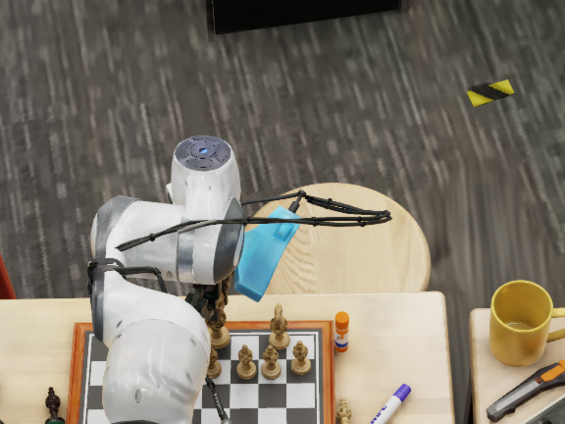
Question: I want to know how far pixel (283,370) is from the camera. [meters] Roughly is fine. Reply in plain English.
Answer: The camera sees pixel (283,370) at a depth of 2.5 m.

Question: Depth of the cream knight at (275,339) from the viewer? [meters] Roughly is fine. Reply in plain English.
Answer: The camera sees the cream knight at (275,339) at a depth of 2.5 m.

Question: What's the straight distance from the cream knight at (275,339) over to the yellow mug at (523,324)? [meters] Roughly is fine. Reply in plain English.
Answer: From the cream knight at (275,339) to the yellow mug at (523,324) it is 0.4 m.

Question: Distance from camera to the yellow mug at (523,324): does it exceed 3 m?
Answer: No

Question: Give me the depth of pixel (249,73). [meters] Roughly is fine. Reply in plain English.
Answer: Along the camera's viewing axis, pixel (249,73) is 4.1 m out.

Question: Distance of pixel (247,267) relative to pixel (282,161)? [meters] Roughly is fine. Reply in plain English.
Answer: The straight-line distance between pixel (282,161) and pixel (247,267) is 1.7 m.

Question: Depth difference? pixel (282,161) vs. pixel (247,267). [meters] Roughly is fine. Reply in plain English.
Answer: Behind pixel (247,267), at a greater camera distance, sits pixel (282,161), by 1.7 m.

